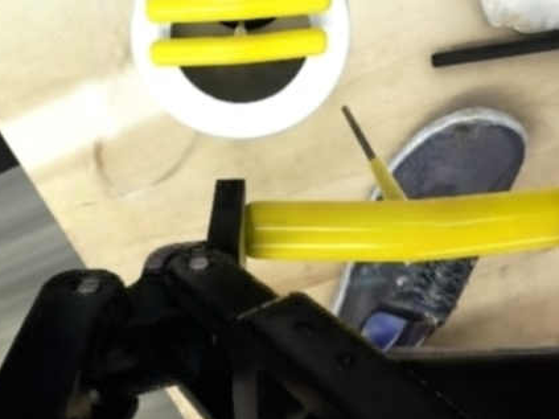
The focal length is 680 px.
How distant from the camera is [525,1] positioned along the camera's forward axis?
1.432 feet

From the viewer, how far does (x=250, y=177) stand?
1.664 ft

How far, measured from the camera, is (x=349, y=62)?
0.47 m

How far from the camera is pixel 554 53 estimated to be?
1.549ft

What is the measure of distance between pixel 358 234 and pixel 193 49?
17.0cm

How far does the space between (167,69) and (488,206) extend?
7.77 inches

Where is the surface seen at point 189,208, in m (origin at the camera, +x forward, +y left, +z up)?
(0.517, 0.069, 0.001)

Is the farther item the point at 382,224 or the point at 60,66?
the point at 60,66

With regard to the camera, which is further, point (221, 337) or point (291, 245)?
point (291, 245)

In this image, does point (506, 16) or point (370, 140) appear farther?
point (370, 140)

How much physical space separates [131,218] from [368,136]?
19.0cm

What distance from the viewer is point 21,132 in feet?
1.59

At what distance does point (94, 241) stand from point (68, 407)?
455 mm

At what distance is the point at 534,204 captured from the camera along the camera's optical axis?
0.15m

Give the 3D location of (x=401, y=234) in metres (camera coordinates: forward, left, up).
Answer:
(0.150, -0.026, -0.005)

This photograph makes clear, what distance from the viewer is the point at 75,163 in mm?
497

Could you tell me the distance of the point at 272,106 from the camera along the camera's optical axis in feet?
1.06
